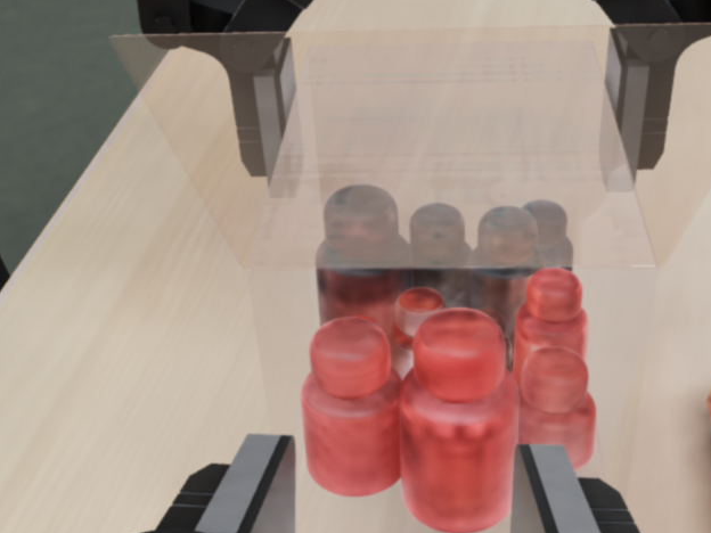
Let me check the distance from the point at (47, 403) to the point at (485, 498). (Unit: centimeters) 21.5 centimetres
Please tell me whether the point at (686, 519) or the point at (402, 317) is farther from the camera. the point at (686, 519)
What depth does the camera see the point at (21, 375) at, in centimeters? 40.4 centimetres
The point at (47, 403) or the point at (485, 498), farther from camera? the point at (47, 403)
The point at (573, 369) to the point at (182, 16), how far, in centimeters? 12.5 centimetres
